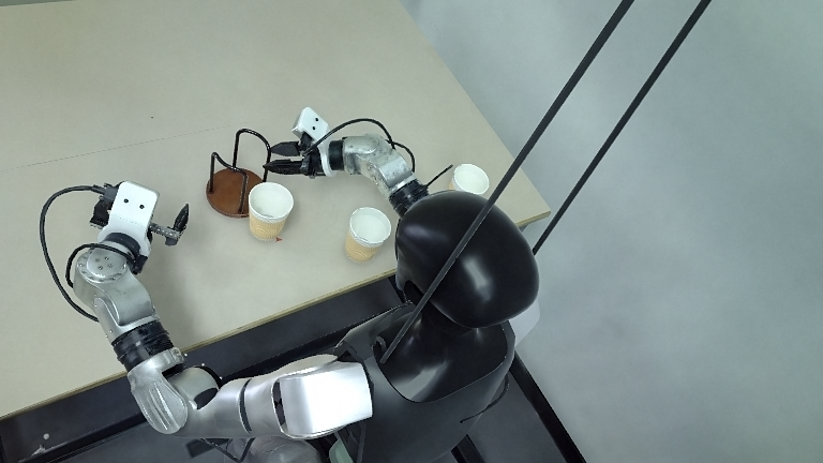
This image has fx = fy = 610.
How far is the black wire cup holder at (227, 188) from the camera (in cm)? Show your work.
True size: about 10.0 cm
Edge pixels: (210, 167), (266, 178)
Apparent size = sqrt((266 - 210)^2 + (178 - 167)^2) = 57 px
Distance = focal length * true size / apparent size = 610 * 10.0 / 57 = 107.0 cm
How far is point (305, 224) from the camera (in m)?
1.095
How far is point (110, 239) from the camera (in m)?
0.778
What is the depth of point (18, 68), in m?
1.090
